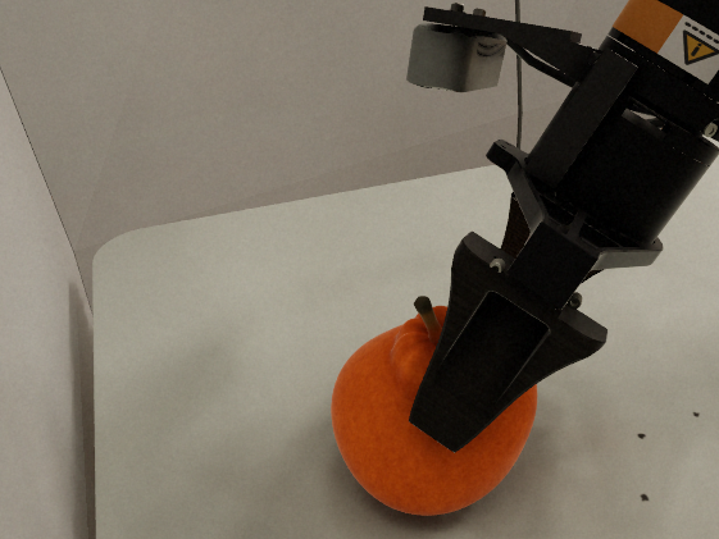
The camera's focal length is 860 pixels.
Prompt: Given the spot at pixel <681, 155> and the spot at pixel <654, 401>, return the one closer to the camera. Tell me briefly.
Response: The spot at pixel <681, 155> is closer.

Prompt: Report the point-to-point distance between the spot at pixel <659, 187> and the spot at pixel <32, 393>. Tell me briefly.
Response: ~268 mm

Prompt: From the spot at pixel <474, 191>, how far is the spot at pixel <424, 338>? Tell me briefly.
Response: It's about 270 mm.

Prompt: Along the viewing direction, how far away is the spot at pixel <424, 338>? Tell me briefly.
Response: About 326 mm from the camera.

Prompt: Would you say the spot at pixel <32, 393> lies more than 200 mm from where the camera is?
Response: yes

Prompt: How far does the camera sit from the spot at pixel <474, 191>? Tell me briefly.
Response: The spot at pixel <474, 191> sits about 579 mm away.

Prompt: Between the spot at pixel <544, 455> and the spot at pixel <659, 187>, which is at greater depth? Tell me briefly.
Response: The spot at pixel <544, 455> is the farther one.

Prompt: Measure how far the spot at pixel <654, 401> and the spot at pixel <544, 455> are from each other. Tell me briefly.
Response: My estimate is 65 mm.

